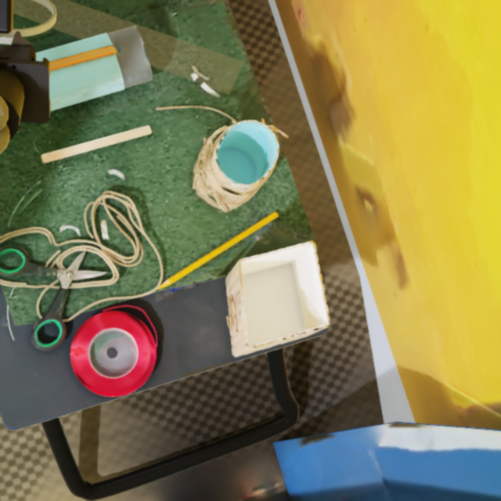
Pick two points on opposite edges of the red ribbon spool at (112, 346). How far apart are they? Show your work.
Actual size ~ 9.5 cm
Endpoints: (94, 315), (137, 388)
Size in the image = sqrt((137 - 94)**2 + (388 - 315)**2) = 85 px
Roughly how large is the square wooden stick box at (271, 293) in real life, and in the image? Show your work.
Actual size ~ 9.5 cm
Endpoints: (261, 253), (284, 342)
Size in the image = sqrt((284 - 261)**2 + (342 - 253)**2) = 92 px
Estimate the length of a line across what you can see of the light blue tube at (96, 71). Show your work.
Actual size ~ 6.5 cm
Endpoints: (86, 38), (103, 95)
Size in the image = sqrt((103 - 86)**2 + (95 - 38)**2) = 59 px
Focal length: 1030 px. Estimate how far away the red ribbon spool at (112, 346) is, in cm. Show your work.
Distance = focal length * actual size / size in the image = 1030 * 9.5 / 85 = 115.1 cm
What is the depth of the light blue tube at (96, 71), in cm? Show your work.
Distance = focal length * actual size / size in the image = 1030 * 6.5 / 59 = 113.5 cm
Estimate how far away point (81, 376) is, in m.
1.138
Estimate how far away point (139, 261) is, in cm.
117.7
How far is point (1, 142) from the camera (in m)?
0.923
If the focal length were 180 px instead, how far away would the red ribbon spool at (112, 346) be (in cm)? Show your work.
Distance = focal length * actual size / size in the image = 180 * 9.5 / 85 = 20.1 cm
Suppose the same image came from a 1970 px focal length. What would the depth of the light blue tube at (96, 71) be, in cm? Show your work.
Distance = focal length * actual size / size in the image = 1970 * 6.5 / 59 = 217.0 cm
